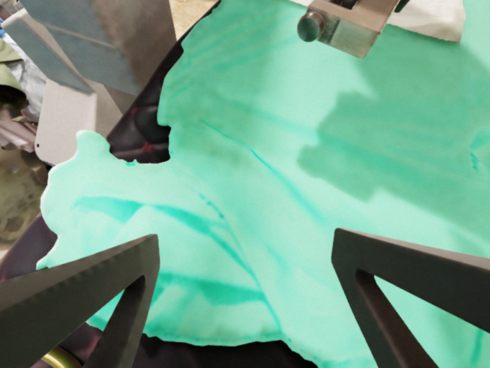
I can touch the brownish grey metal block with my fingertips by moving eight centimetres right, eleven centimetres up and eight centimetres forward.
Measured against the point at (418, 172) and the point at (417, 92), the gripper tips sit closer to the point at (418, 172).
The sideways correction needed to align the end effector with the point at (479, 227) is seventeen centimetres right.
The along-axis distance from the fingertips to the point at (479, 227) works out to seven centimetres.
